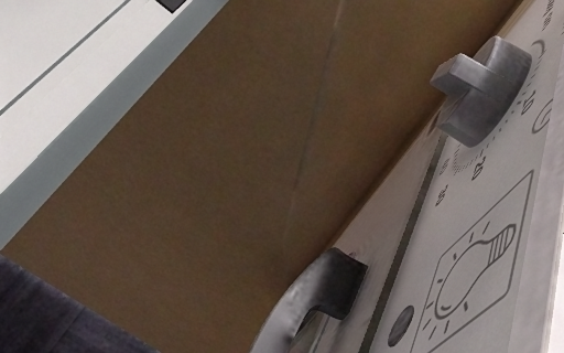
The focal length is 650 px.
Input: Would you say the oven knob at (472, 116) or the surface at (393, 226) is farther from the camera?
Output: The surface at (393, 226)
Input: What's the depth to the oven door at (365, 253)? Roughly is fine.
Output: 30 cm
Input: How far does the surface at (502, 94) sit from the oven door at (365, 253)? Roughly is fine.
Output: 11 cm
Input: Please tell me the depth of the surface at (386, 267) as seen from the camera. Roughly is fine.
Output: 24 cm
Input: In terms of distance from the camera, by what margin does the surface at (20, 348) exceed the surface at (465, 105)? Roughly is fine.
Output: 47 cm
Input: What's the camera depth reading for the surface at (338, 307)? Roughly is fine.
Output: 26 cm
